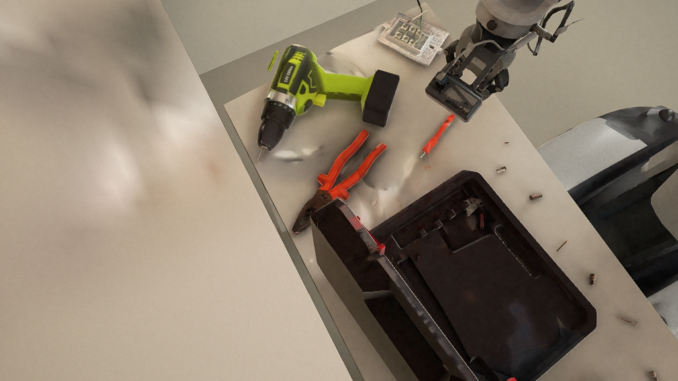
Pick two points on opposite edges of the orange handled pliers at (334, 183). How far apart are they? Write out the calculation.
True span ≈ 6.1 cm
Endpoints: (320, 173), (349, 195)
Apparent span = √((349 − 320)² + (195 − 173)²) = 36 px
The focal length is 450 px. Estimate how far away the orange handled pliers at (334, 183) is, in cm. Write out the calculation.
Distance from the camera = focal length × true span / apparent span = 450 × 6.1 / 36 = 76.2 cm
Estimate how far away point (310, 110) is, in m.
0.813
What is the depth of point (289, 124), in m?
0.764
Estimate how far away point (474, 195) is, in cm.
72.6
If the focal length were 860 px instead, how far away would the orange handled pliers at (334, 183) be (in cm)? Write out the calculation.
Distance from the camera = focal length × true span / apparent span = 860 × 6.1 / 36 = 145.7 cm
